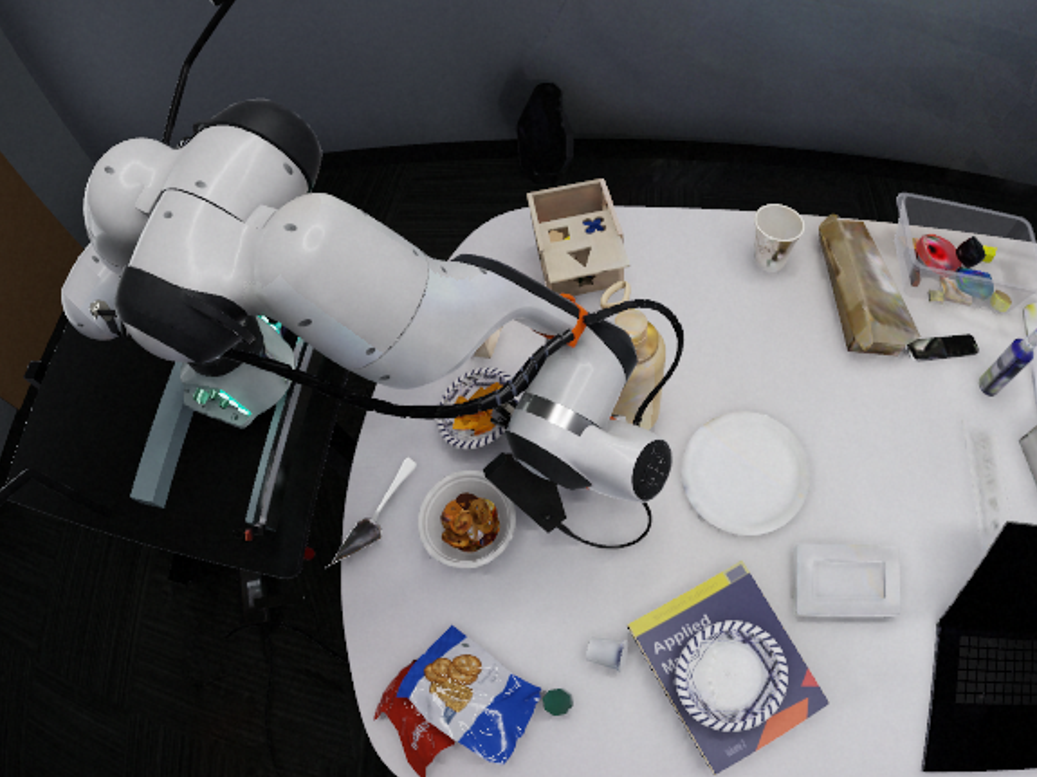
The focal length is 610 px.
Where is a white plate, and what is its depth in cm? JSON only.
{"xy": [760, 462], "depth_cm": 92.4}
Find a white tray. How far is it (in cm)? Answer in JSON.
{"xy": [866, 586], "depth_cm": 80.9}
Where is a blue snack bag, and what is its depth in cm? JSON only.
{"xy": [457, 675], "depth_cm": 75.0}
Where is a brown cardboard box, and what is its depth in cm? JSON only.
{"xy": [864, 307], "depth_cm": 96.4}
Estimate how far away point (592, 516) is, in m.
0.895
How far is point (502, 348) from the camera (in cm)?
103.7
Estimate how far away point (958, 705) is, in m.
0.714
